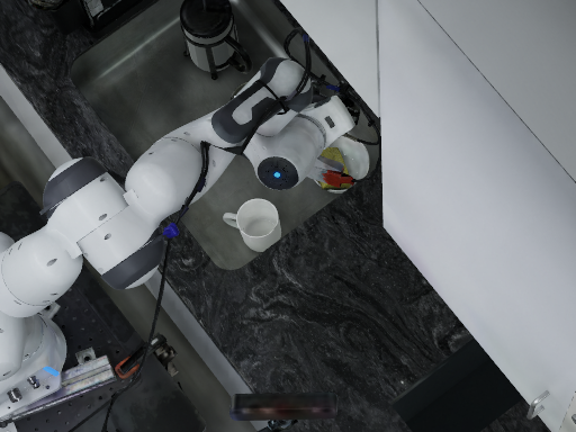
From this vantage point, how far off is the white mug near (255, 228)?
Options: 807 cm | 537 cm | 358 cm | 1212 cm

358 cm

Compute the depth of pixel (233, 428) in camera coordinates.
Options: 421 cm | 259 cm

421 cm

What is the distance between the camera and the wall cupboard door near (440, 188)?
Options: 479 cm | 244 cm

244 cm

